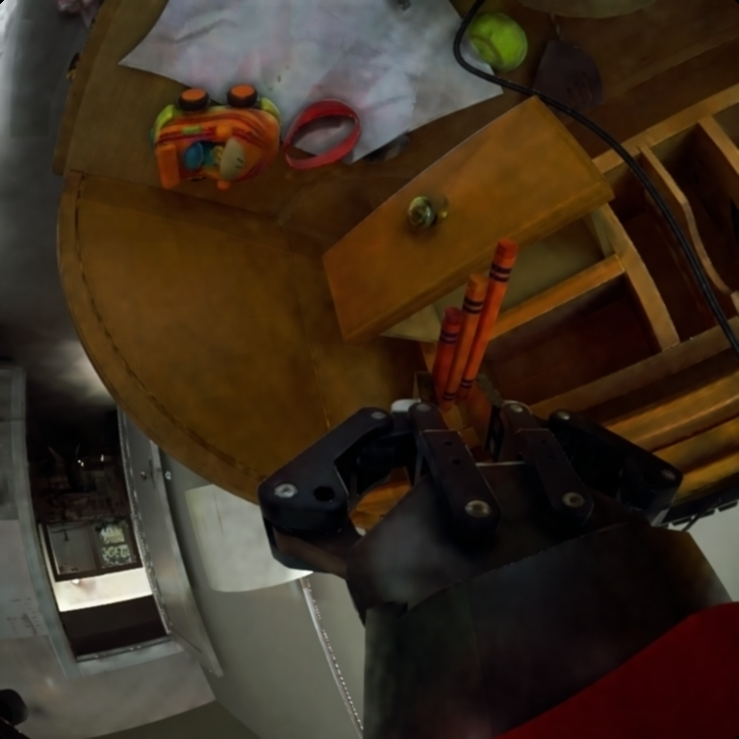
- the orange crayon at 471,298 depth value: 12.9 cm
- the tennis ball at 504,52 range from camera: 19.8 cm
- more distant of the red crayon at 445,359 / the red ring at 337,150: the red ring
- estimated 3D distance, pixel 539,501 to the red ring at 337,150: 35.8 cm
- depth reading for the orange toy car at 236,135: 23.7 cm
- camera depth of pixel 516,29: 18.2 cm
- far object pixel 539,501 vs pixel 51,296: pixel 51,296
